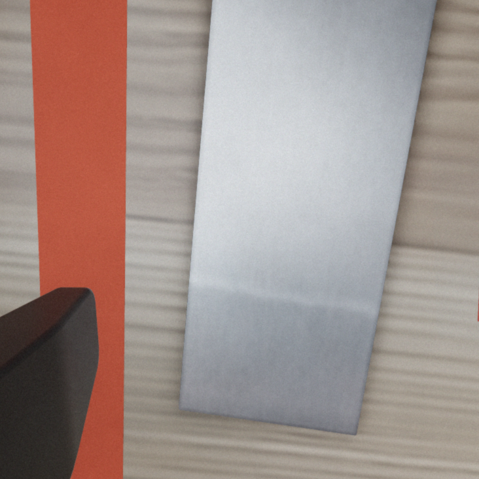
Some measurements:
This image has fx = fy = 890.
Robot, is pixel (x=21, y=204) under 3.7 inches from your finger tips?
No.
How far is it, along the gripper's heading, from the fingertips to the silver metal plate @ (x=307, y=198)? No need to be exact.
3 inches.
